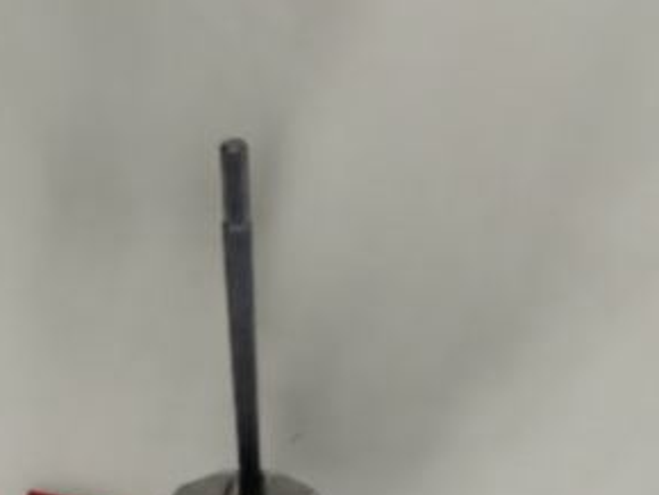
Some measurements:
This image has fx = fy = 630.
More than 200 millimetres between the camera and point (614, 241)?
No
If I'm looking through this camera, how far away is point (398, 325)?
141 millimetres from the camera.
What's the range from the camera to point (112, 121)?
Approximately 108 millimetres.
